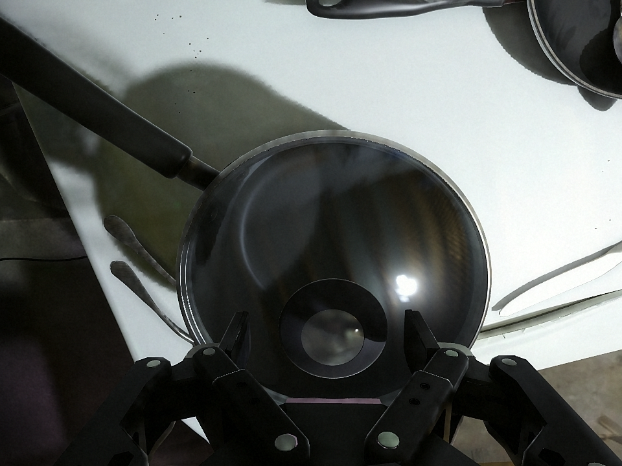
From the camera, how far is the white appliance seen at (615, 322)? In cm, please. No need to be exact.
About 43 centimetres from the camera.

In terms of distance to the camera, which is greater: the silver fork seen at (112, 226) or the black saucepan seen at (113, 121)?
the silver fork

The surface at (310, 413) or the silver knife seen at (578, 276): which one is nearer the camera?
Should be the surface at (310, 413).

